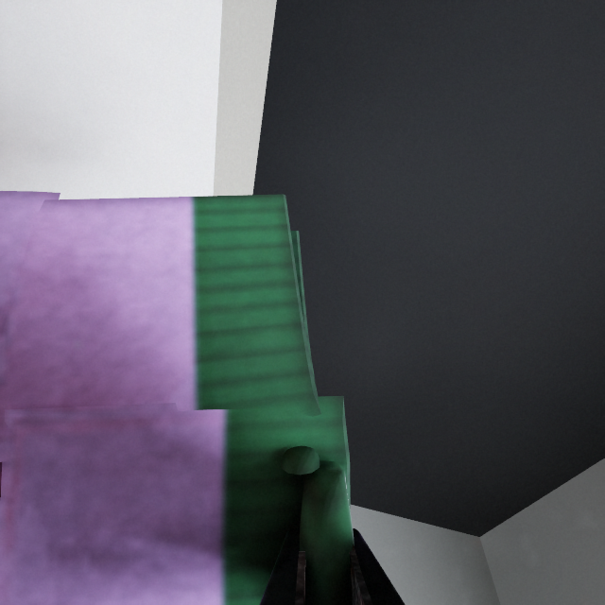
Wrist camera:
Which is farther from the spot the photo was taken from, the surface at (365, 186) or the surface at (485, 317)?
That's the surface at (485, 317).

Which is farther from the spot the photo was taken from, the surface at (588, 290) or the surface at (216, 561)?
That's the surface at (588, 290).

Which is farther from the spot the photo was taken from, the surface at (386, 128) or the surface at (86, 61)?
That's the surface at (386, 128).

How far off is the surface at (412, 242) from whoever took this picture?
It's 41.3 inches away.

